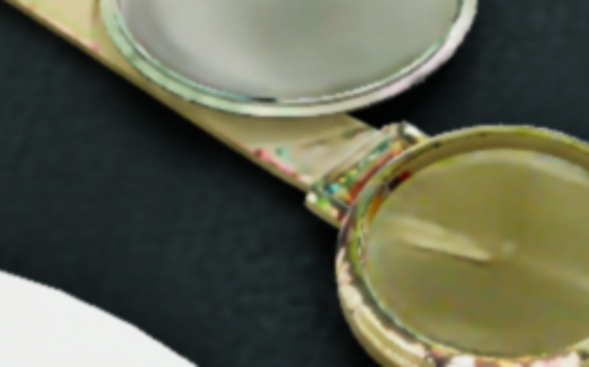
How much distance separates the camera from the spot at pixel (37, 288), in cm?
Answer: 25.3 centimeters
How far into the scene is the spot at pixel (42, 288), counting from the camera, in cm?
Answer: 25.3 centimeters
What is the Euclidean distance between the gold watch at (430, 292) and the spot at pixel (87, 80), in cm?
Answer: 4.9 centimeters
